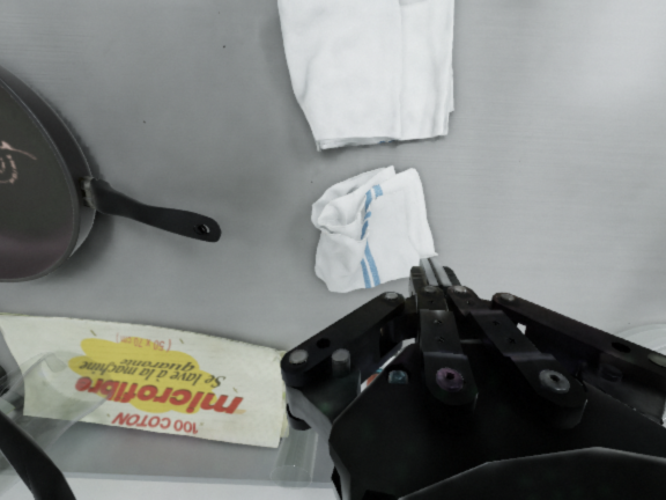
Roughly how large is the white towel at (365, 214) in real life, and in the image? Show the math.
True size ≈ 16.0 cm
Edges: (356, 176), (381, 283)
Apparent size = sqrt((381 - 356)^2 + (283 - 176)^2) = 110 px
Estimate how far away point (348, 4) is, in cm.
28.1
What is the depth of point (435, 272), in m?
0.14
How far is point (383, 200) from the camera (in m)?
0.36
